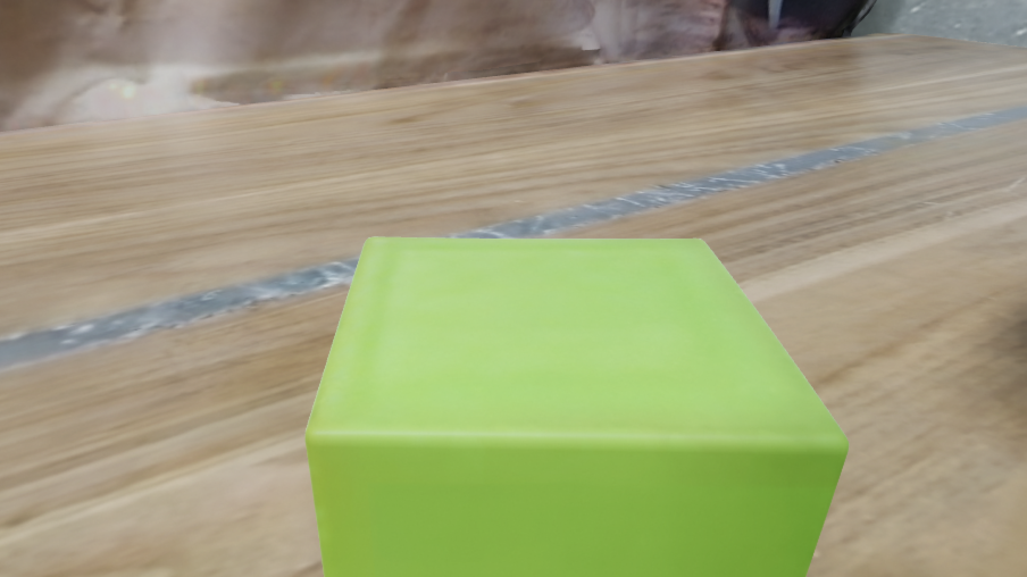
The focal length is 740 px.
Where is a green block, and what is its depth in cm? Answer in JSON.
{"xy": [582, 404], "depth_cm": 7.7}
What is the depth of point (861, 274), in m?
0.24
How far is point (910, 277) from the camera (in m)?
0.23
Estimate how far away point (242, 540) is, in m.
0.14
